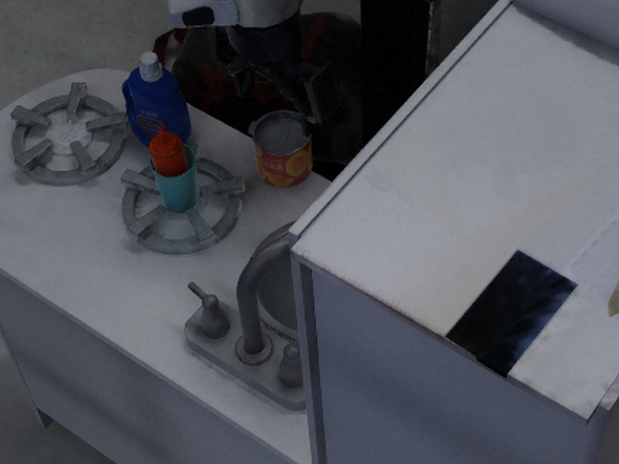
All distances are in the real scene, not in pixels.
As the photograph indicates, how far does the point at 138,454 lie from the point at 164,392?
25.1 cm

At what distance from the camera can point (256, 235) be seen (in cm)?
138.0

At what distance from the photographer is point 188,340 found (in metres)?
1.286

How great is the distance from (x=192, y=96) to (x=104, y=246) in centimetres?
47.6

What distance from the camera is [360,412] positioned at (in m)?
1.070

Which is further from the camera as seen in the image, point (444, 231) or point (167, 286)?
point (167, 286)

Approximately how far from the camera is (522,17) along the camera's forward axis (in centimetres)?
102.4

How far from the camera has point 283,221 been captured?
4.561ft

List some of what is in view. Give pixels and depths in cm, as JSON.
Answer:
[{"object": "orange-red ketchup bottle", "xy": [172, 153], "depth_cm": 132.0}, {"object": "tin can", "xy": [285, 165], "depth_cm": 138.9}, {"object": "teal cup", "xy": [174, 199], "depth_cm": 136.4}, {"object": "faucet spout", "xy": [251, 312], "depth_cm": 120.2}]

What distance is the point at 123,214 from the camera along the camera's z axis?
1.391 meters

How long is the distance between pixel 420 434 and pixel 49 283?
1.650 ft

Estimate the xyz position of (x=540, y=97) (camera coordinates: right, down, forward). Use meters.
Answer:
(0.175, -0.102, 0.971)

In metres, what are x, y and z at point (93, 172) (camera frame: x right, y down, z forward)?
(-0.244, -0.066, 1.432)

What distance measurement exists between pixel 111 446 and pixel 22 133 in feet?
1.369

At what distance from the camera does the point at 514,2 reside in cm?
103.4

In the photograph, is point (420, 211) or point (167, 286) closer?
point (420, 211)

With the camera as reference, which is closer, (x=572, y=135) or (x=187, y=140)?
(x=572, y=135)

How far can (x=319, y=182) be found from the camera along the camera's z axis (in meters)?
1.421
